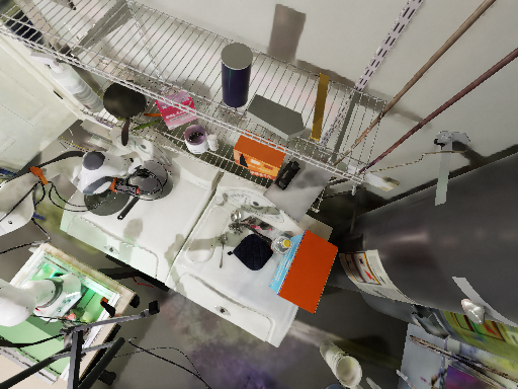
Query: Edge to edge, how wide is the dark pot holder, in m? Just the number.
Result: 0.176
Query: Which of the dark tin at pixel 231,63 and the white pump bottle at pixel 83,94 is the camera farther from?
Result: white pump bottle
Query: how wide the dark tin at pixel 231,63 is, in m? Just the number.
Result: 0.072
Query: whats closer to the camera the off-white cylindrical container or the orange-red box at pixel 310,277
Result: orange-red box
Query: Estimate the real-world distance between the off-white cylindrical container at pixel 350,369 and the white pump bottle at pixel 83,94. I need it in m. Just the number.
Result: 2.360
